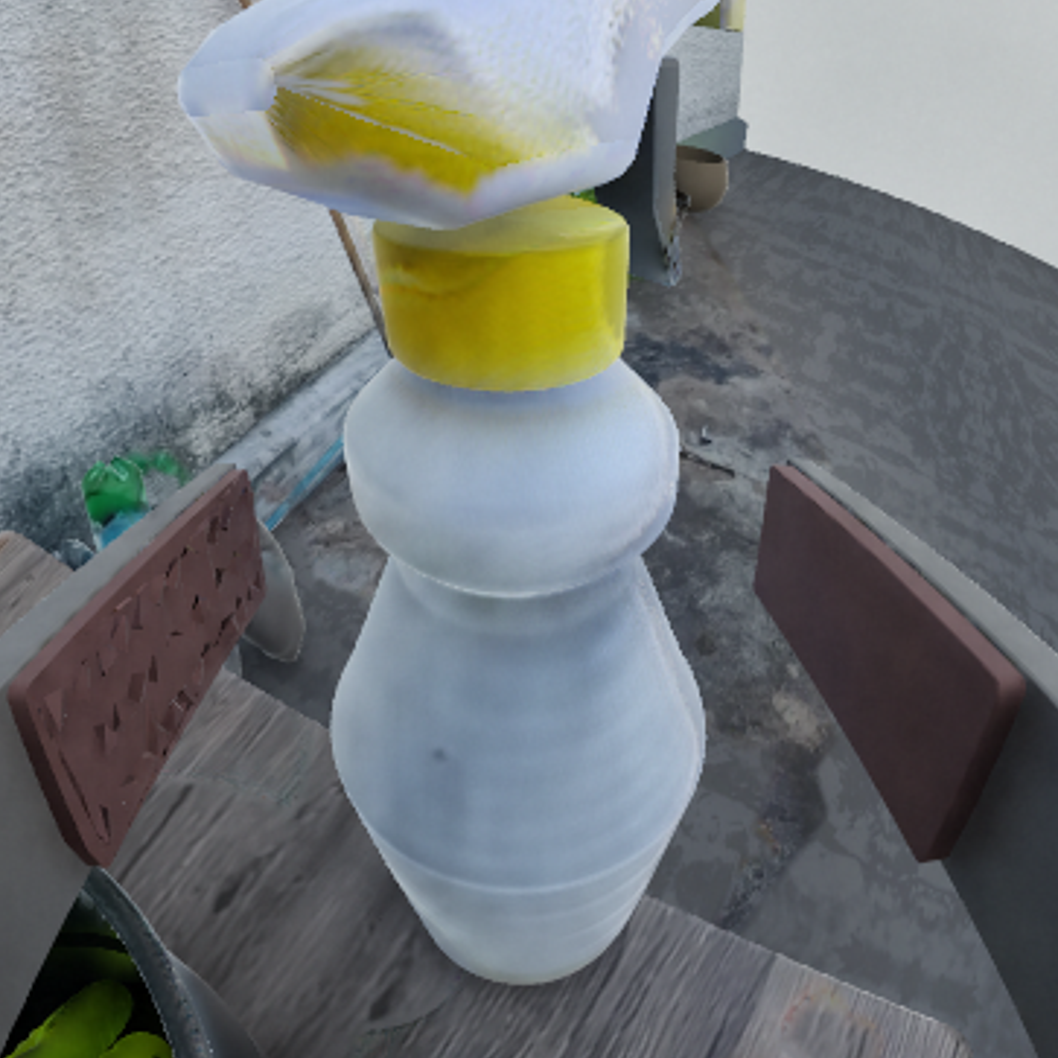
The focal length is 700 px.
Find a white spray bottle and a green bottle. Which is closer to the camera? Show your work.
White spray bottle: pixel (467, 680), depth ≈ 10.2 cm
Green bottle: pixel (103, 508), depth ≈ 85.3 cm
Depths: 10.2 < 85.3
Answer: white spray bottle
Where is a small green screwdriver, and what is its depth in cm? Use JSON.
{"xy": [106, 1018], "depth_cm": 18.2}
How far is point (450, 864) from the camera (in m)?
0.121
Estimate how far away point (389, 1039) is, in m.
0.220
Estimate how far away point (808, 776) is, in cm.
101.4
